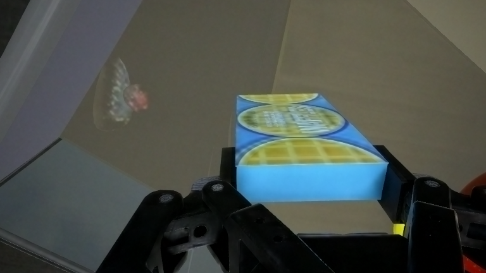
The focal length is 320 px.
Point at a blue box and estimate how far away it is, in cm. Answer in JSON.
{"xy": [293, 135], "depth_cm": 17.0}
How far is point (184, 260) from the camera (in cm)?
11.9
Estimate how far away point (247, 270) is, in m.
0.101
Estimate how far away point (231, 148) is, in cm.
15.7
